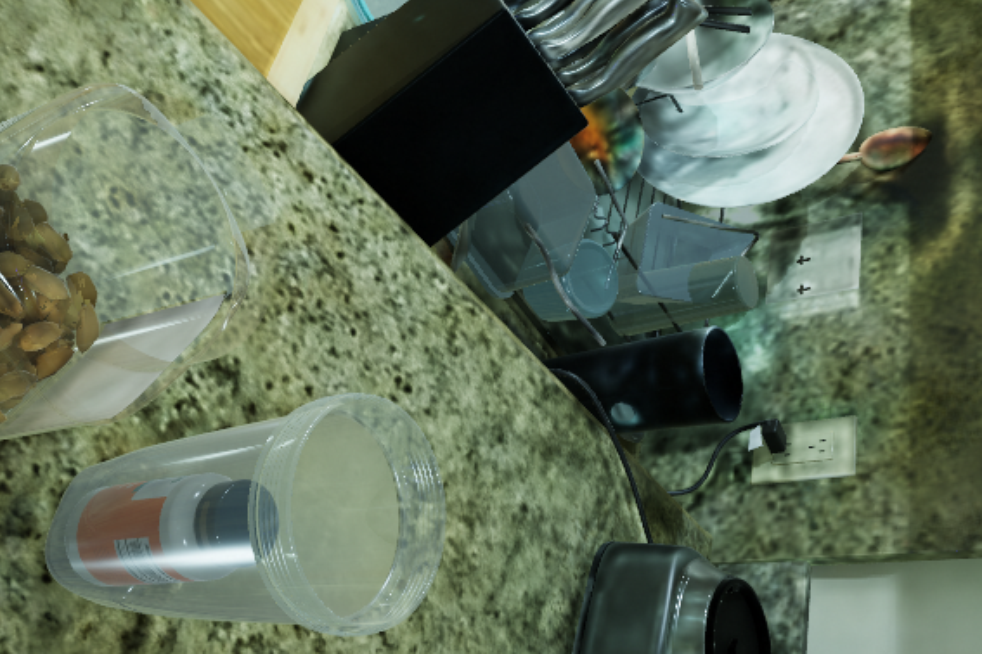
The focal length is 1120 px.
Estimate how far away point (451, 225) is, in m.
0.90
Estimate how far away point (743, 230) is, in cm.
127.0
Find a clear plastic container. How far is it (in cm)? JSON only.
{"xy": [213, 502], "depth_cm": 46.8}
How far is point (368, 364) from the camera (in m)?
0.77
